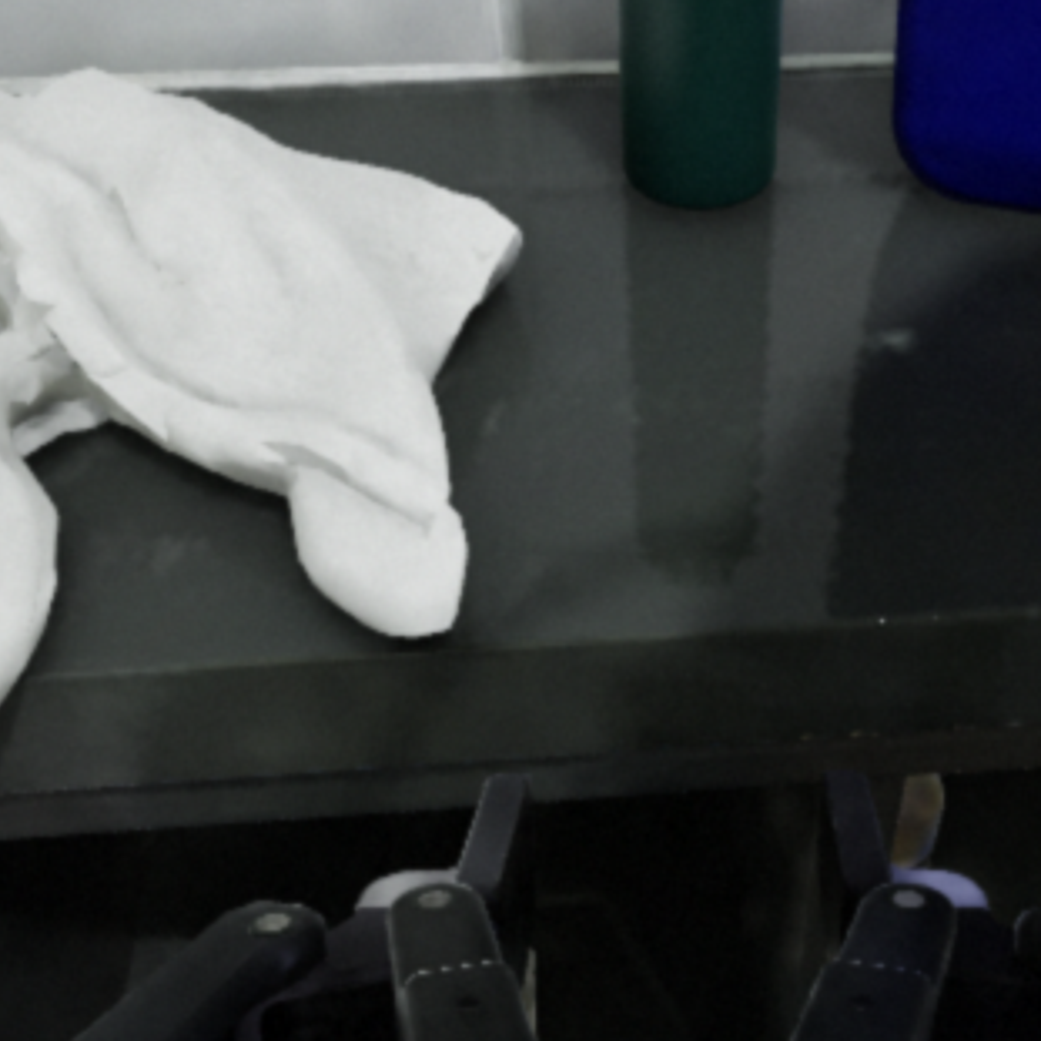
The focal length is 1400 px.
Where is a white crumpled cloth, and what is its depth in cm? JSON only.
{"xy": [225, 302], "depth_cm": 26.8}
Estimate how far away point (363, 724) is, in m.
0.266
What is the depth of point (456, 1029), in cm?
14.2
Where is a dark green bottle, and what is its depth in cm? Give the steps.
Pixel: (671, 11)
Edge pixels: (615, 13), (782, 13)
Apparent span = 782 - 615 = 167 px
Actual span: about 3.8 cm
Depth = focal length * actual span / apparent span = 1400 * 3.8 / 167 = 31.9 cm
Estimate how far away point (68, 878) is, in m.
0.480
